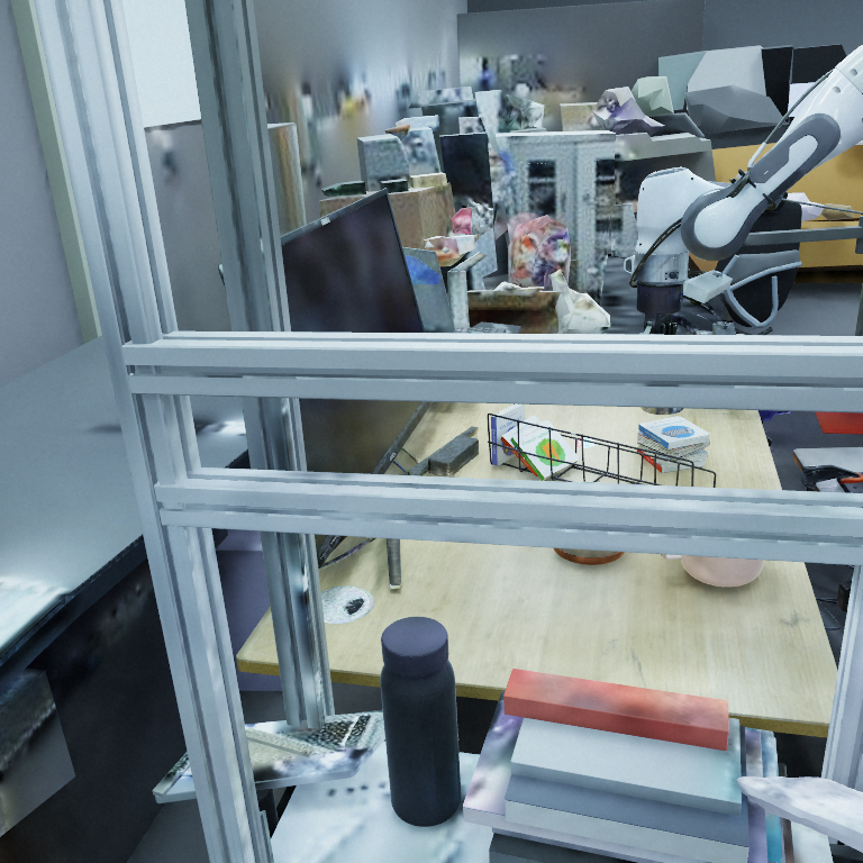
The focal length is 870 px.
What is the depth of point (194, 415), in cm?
211.7
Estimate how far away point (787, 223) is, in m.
3.069
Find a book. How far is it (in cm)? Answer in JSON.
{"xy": [672, 773], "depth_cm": 80.0}
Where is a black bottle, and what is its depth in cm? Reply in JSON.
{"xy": [415, 763], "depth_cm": 90.8}
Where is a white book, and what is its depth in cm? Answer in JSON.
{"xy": [673, 429], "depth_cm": 161.6}
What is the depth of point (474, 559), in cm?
135.8
